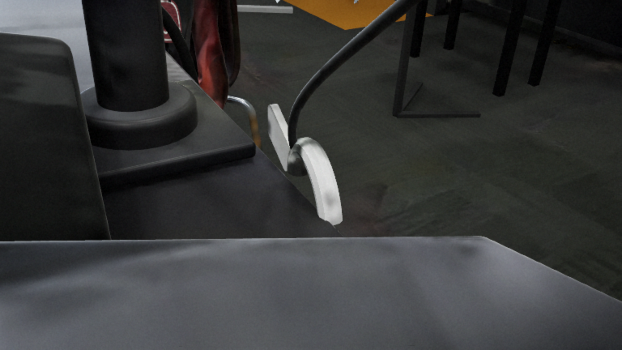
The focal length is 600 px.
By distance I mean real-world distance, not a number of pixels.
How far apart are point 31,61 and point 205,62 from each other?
92.5 centimetres

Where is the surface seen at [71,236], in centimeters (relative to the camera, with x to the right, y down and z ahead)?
(-5.2, 1.3, 13.1)

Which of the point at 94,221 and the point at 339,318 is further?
the point at 94,221

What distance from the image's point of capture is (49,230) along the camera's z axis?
0.131 meters

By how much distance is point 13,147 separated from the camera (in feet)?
0.498

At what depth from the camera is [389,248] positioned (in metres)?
0.109

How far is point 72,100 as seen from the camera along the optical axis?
0.175m

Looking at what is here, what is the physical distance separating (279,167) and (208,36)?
2.522ft

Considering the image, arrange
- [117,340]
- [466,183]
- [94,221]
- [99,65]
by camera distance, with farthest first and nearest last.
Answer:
[466,183]
[99,65]
[94,221]
[117,340]

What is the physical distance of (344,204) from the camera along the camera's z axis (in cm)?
166.9

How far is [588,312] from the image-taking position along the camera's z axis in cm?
9.8

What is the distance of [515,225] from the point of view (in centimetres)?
163.0

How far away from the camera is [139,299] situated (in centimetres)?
9.3

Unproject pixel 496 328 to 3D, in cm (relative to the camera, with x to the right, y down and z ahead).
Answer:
(2.9, 2.4, 9.3)

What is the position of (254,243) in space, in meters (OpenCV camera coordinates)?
(-0.010, 0.012, 0.107)

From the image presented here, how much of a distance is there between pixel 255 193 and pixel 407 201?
1517 millimetres

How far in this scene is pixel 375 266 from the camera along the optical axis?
4.10 inches

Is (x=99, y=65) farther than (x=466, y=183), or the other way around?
(x=466, y=183)

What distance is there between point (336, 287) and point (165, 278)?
0.091 feet

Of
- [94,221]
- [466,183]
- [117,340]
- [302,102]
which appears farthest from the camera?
[466,183]

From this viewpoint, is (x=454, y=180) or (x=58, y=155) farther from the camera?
(x=454, y=180)

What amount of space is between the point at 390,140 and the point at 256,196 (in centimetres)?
182.7
